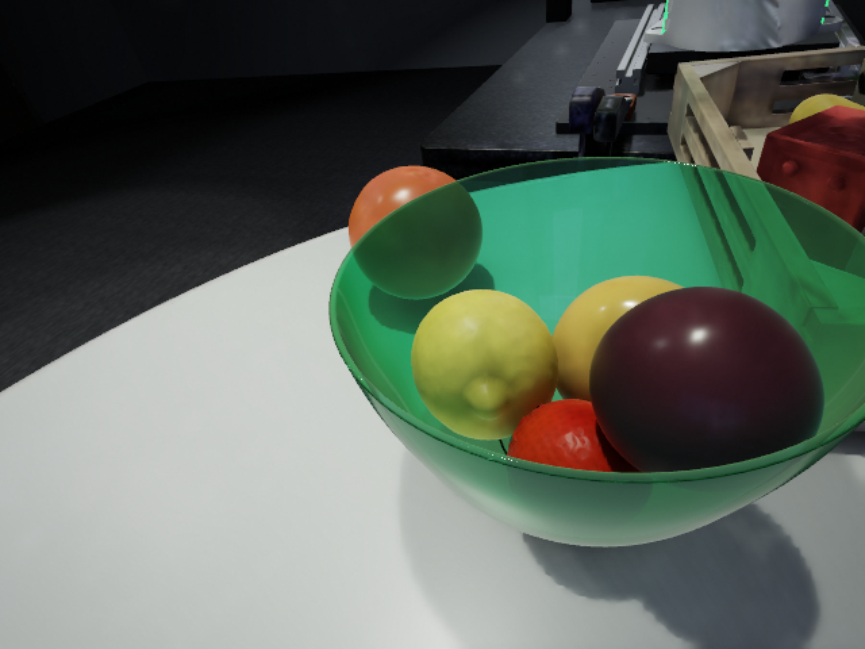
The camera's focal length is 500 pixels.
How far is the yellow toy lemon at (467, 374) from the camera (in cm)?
17.5
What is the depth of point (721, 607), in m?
0.15
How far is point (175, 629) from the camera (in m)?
0.17
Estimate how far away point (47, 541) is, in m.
0.20
